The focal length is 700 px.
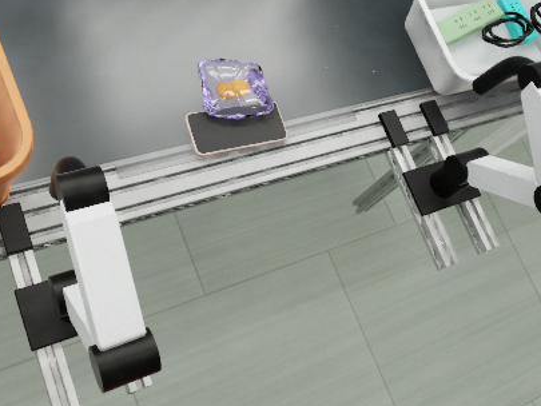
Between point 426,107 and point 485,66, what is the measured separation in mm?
144

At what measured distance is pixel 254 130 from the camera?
1.081m

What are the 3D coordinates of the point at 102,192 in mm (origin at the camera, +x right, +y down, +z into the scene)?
(-155, -10, 661)

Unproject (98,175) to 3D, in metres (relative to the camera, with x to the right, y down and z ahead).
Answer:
(-0.159, -0.026, 0.661)

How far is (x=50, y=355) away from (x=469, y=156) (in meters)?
0.664

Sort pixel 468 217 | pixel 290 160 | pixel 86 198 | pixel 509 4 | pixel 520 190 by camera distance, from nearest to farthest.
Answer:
pixel 86 198 → pixel 520 190 → pixel 290 160 → pixel 468 217 → pixel 509 4

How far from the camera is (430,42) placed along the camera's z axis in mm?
1186

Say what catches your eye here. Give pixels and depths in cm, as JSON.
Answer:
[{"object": "phone", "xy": [202, 135], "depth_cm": 105.1}, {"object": "snack", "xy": [231, 92], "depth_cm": 106.4}]

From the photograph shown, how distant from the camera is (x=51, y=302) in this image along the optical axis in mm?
915

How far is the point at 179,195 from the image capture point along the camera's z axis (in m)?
1.033

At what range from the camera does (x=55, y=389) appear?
890 mm

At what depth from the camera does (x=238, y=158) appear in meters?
1.080

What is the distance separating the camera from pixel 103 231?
26.08 inches

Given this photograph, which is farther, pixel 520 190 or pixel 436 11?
pixel 436 11

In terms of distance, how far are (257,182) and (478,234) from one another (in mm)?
395

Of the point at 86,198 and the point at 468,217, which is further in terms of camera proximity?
the point at 468,217

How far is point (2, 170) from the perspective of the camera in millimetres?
783

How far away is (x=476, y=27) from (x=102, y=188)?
2.718 feet
